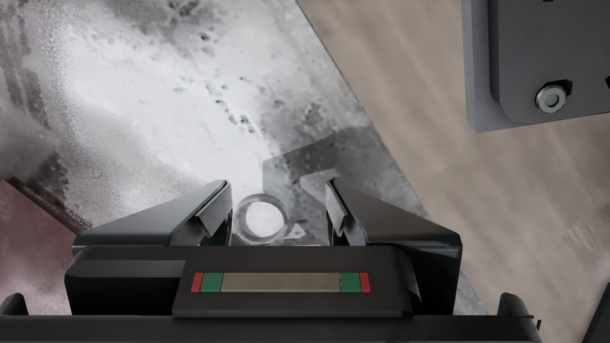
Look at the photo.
### teleop check: sideways distance from claw to the surface at [493, 113]?
(1) 70 mm to the right (2) 70 mm to the left
1

### Is the pointing axis of your fingers within 30 mm of the grey ring at [247, 202]?
(1) Yes (2) No
1

### Work out where to send the fingers, relative to themselves, to reach the surface at [39, 208].
(1) 92 mm to the left; 13 mm down; 16 mm forward (2) 92 mm to the right; 13 mm down; 16 mm forward
1

